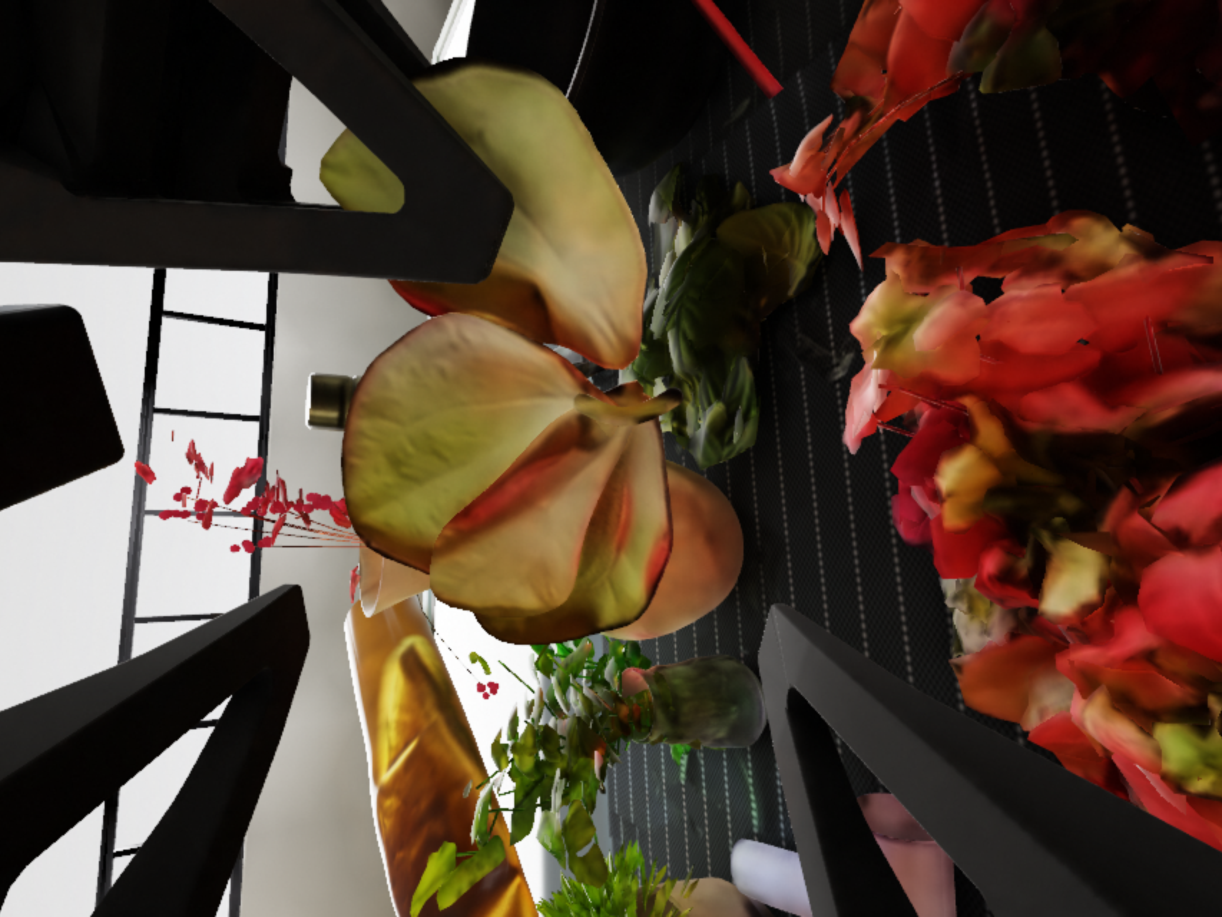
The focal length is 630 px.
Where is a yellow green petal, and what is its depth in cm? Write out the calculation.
Pixel: (569, 532)
Edge pixels: (483, 628), (574, 109)
Size in the image = √((574 − 483)² + (628 − 109)²) = 527 px
True size ≈ 9.4 cm
Distance from the camera = focal length × true size ÷ size in the image = 630 × 9.4 ÷ 527 = 11.2 cm
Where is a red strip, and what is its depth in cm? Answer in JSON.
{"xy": [732, 37], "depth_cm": 28.1}
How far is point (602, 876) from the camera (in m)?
0.24
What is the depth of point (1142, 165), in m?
0.20
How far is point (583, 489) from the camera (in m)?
0.11
